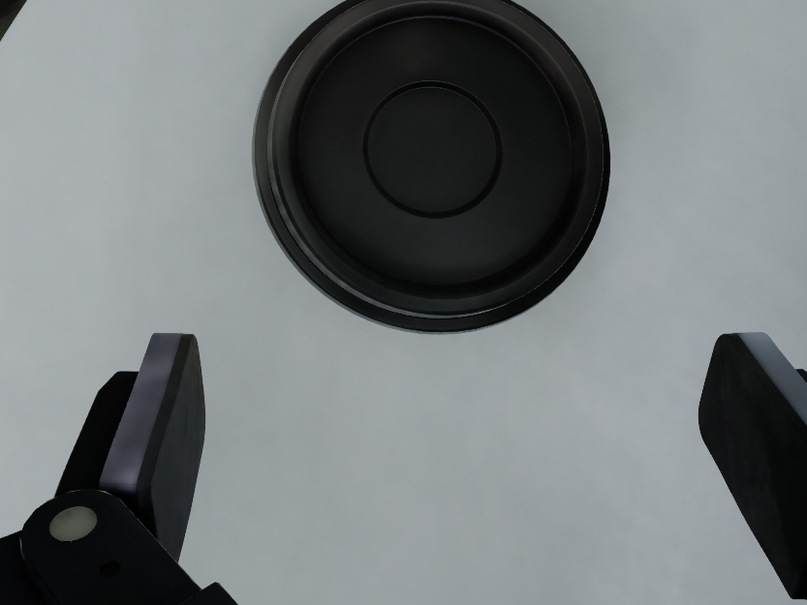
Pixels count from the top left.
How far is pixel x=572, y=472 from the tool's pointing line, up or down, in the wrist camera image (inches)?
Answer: Shift 4.5 inches down to line up.
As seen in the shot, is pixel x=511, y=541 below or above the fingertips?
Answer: Pixel x=511, y=541 appears below the fingertips in the shot.
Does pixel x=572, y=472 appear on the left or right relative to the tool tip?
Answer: right
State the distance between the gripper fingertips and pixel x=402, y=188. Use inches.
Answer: Close to 1.8 inches.
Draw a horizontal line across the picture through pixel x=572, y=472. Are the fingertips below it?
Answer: No.
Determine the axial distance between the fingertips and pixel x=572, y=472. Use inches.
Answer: Something like 3.5 inches.
